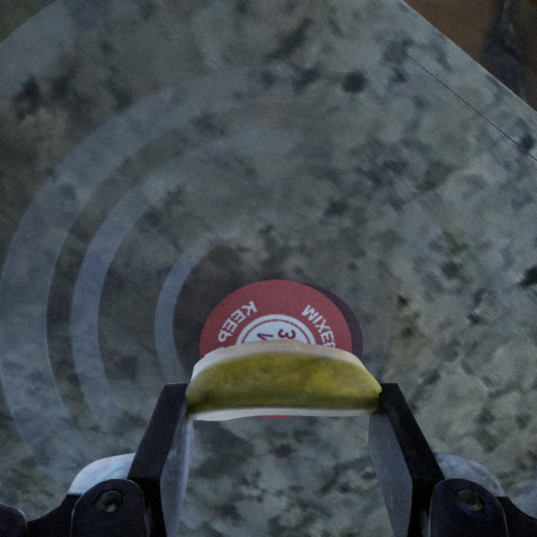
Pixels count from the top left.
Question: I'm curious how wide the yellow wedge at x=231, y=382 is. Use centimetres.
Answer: About 2.1 cm.

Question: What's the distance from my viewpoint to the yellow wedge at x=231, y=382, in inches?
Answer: About 4.3 in.

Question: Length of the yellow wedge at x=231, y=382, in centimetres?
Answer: About 4.8 cm.

